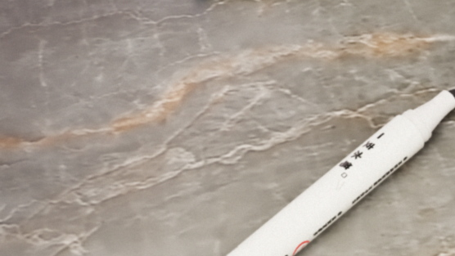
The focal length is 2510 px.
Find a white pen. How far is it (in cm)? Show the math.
Location: (270, 244)
Endpoints: (304, 191), (331, 224)
Size in the image = √((331 − 304)² + (224 − 191)²) = 43 px
Physical size ≈ 1.4 cm
Distance = focal length × physical size / size in the image = 2510 × 1.4 / 43 = 81.7 cm
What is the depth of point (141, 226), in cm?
83.0
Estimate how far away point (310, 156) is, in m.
0.839
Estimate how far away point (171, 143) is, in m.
0.850
